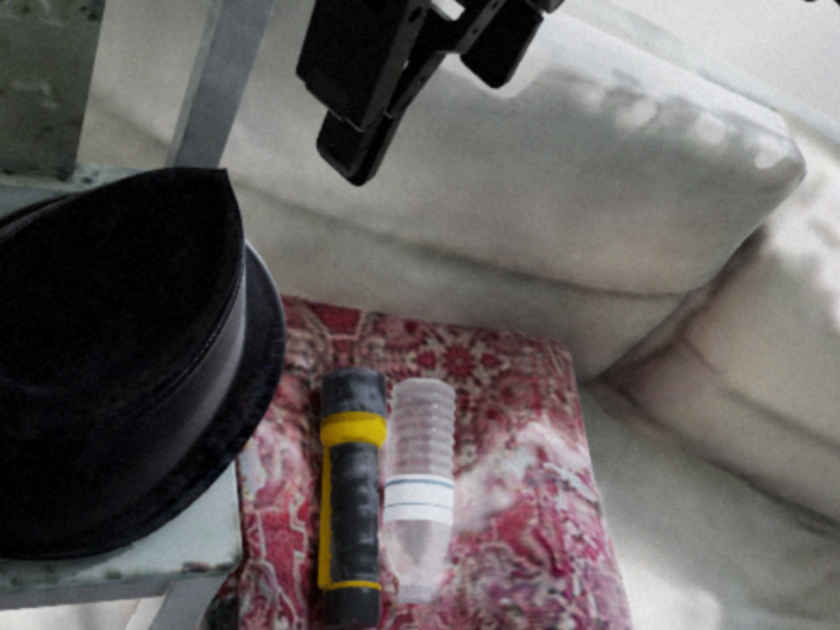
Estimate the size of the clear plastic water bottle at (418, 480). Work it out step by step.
True span ≈ 18.0 cm
Endpoints: (413, 584), (425, 377)
Span in the image = √((425 - 413)² + (584 - 377)²) = 207 px
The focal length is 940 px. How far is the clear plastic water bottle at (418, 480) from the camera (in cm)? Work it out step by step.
Distance = focal length × true span / span in the image = 940 × 18.0 / 207 = 81.7 cm
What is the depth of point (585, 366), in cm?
117.9
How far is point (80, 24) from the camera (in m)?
0.545
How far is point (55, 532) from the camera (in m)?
0.482
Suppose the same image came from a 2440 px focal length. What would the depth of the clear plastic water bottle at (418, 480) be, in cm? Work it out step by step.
Distance = focal length × true span / span in the image = 2440 × 18.0 / 207 = 212.2 cm
